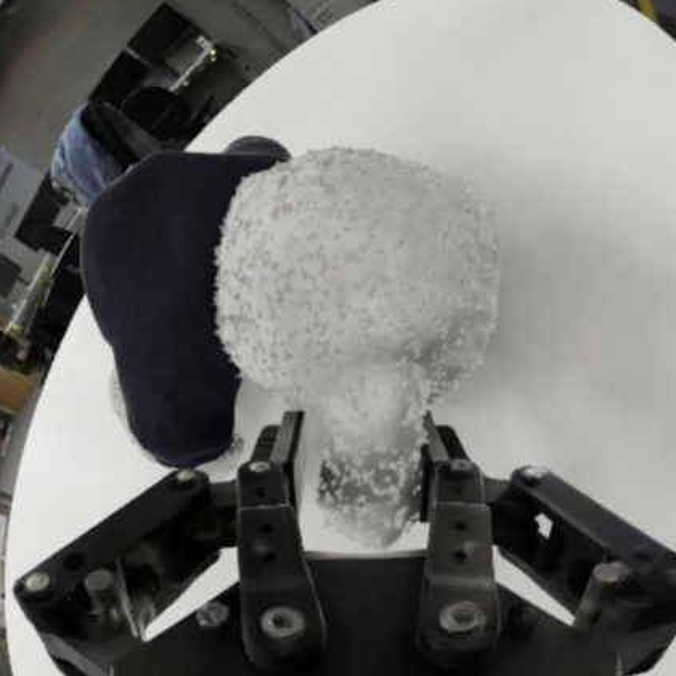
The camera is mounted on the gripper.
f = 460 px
Input: Depth of the white stuffed toy near 299,244 from the viewer?
Output: ~13.0cm
Input: Could you figure out which of the point at 76,488 and the point at 222,575 is farther away?
Output: The point at 76,488
Input: What's the as-the-crow-flies distance from the point at 551,397 to the white stuffed toy near 299,244?
Output: ~12.1cm
Input: does the camera sit more than 3.1cm from the point at 326,602
Yes or no?
Output: Yes
Input: Tell me the distance between the camera and the point at 488,407.
Output: ~19.4cm
Input: More than 42cm between the camera and the point at 570,61? Yes or no?
Output: No
